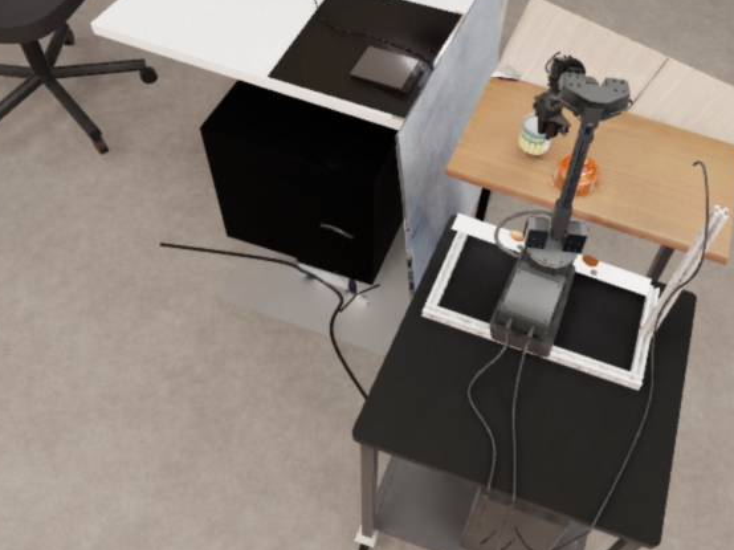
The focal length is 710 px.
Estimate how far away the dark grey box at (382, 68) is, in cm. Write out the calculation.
Real size: about 14.0 cm
Opposite edges: (360, 59), (417, 83)
Apparent size = sqrt((417 - 360)^2 + (83 - 59)^2) = 62 px
Distance from the camera = focal length * real size / apparent size = 710 * 14.0 / 62 = 160.3 cm
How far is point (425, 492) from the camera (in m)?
1.608
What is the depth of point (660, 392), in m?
1.247
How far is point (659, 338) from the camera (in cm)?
131.5
